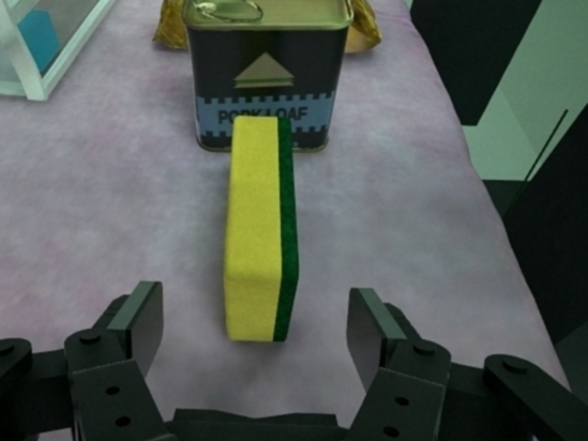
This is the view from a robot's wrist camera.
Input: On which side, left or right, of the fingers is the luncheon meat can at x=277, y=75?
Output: right
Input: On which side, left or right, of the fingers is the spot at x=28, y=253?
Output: left
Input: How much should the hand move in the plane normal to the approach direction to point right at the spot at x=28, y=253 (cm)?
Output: left 12.8 centimetres, down 1.1 centimetres
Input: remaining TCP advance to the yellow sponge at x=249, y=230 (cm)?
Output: ~3.0 centimetres
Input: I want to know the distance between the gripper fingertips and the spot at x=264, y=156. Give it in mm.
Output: ~79 millimetres
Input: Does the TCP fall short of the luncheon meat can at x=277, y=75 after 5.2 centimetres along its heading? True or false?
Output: true
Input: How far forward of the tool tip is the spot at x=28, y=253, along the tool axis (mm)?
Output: ~95 millimetres
